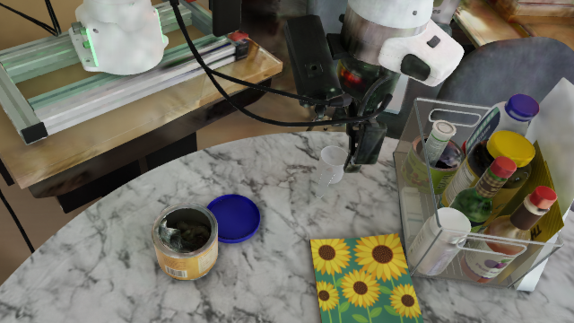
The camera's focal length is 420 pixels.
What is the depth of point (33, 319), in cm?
51.3
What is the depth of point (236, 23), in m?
0.941
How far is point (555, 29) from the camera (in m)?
1.728
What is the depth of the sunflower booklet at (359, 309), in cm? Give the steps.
Actual size ≈ 13.1 cm
Opposite edges: (319, 315), (417, 301)
Size in the image = √((417 − 319)² + (315 − 301)²) = 99 px
Depth = focal length × actual size ÷ size in the image = 420 × 13.1 ÷ 99 = 55.6 cm
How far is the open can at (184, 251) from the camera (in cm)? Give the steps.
Actual size ≈ 10.4 cm
Opposite edges: (183, 202), (186, 280)
Size in the image = √((186 − 183)² + (280 − 202)²) = 78 px
Depth = focal length × actual size ÷ size in the image = 420 × 10.4 ÷ 78 = 56.0 cm
